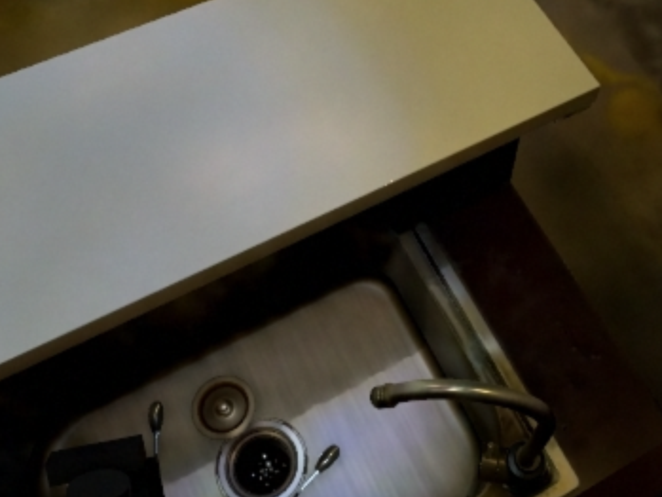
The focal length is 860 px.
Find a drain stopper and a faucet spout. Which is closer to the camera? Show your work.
Drain stopper: pixel (217, 401), depth: about 110.7 cm
Faucet spout: pixel (537, 444), depth: about 77.1 cm
Depths: 77.1 < 110.7
Closer to the camera: faucet spout
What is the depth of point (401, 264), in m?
1.099
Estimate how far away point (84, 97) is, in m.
0.870
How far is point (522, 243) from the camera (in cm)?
105.5
